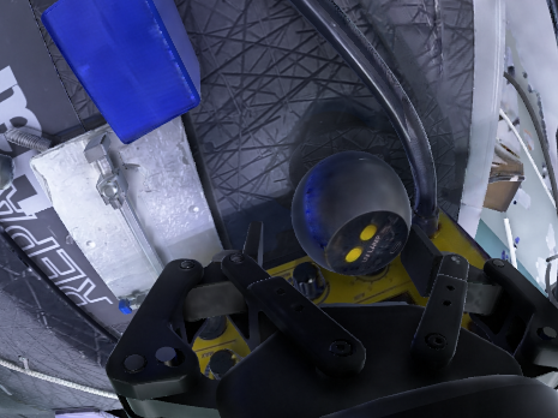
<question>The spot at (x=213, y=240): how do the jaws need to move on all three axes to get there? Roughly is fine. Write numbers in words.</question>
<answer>Left: three inches, down: zero inches, forward: zero inches</answer>
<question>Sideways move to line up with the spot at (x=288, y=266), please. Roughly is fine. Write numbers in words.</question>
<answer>Left: one inch</answer>
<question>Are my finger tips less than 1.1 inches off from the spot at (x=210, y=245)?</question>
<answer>No</answer>
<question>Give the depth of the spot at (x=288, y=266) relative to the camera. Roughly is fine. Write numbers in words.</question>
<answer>Eight inches</answer>
